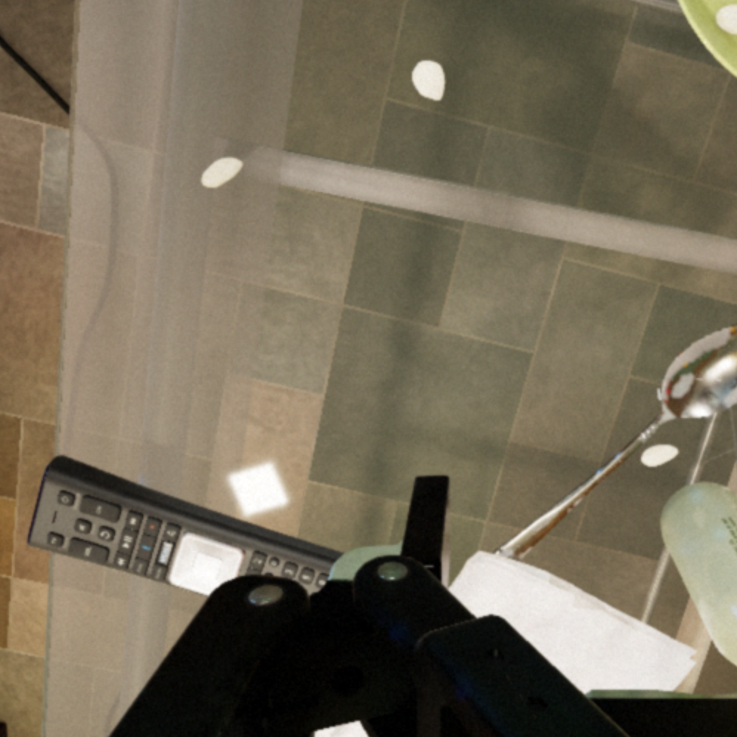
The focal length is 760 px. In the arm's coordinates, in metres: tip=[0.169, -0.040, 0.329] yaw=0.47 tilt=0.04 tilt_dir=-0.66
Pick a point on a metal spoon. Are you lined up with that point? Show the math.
Metal spoon: pixel (690, 393)
Going straight down, the gripper lands at: (523, 288)
Offset right in the picture ≈ 0.092 m
Offset up in the picture ≈ -0.056 m
Picture right, in the arm's axes = (cos(yaw), sin(yaw)) = (cos(0.47), sin(0.47)) = (0.892, 0.453)
Picture up, in the arm's axes = (-sin(yaw), cos(yaw)) = (-0.453, 0.892)
Move = offset right × picture right + offset up × picture up = 0.092 × (0.892, 0.453) + (-0.056) × (-0.453, 0.892) = (0.107, -0.008) m
New position = tip + move = (0.169, -0.040) + (0.107, -0.008) = (0.276, -0.048) m
Length of the move = √(0.107² + (-0.008)²) = 0.107 m
Lined up (within 0.02 m)? 0.107 ≥ 0.02, so no
